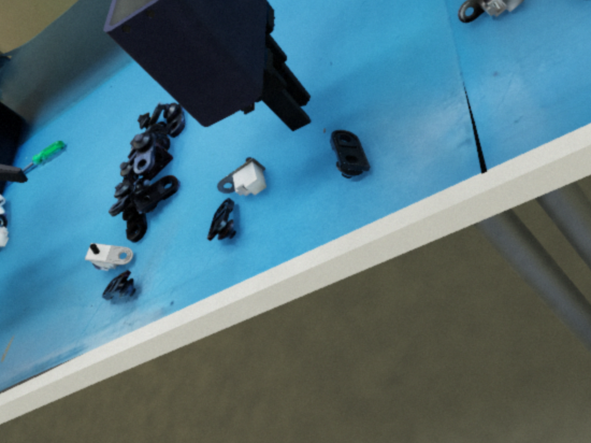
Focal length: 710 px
Tell me the distance from the viewpoint to the black box seen at x=0, y=131.

924 mm.

how far between the white component seen at x=101, y=253 and the black box seen at x=0, y=131

410 mm.

Give the 3D distance separating the spot at x=245, y=168 and the dark elongated component seen at x=143, y=153.

144 mm.

Distance of the white component seen at x=101, y=253 from the lens?

608 mm.

I'm wondering how far the black elongated component seen at x=354, y=166 is from the spot at x=254, y=33.

106 mm.

What is the true 3D distance from the spot at x=264, y=70 to the spot at x=12, y=132?

617 mm.

